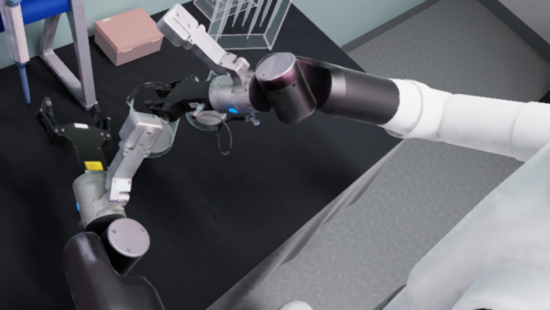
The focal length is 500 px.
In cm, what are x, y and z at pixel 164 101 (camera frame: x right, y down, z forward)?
(-17.7, -8.5, 79.8)

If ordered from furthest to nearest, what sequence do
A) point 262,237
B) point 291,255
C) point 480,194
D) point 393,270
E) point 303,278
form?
1. point 480,194
2. point 393,270
3. point 303,278
4. point 291,255
5. point 262,237

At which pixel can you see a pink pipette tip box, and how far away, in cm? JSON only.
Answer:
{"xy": [123, 34], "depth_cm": 102.4}

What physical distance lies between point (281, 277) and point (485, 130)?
3.616 feet

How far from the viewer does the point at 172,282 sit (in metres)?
0.83

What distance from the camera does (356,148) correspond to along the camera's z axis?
113.5 centimetres

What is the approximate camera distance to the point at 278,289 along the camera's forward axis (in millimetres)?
1690

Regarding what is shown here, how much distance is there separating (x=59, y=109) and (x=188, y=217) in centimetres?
32.2

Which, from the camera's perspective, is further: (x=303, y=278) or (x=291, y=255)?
(x=303, y=278)

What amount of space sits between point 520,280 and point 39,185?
74.5 cm

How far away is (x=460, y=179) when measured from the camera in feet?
7.48

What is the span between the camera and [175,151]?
97.5 cm

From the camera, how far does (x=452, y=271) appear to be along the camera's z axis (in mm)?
495

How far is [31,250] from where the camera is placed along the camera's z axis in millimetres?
785

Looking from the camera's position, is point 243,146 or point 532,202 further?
point 243,146

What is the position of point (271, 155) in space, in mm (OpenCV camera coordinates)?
(-8, 1, 1045)

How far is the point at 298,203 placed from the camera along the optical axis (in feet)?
3.28

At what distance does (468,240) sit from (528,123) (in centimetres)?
32.0
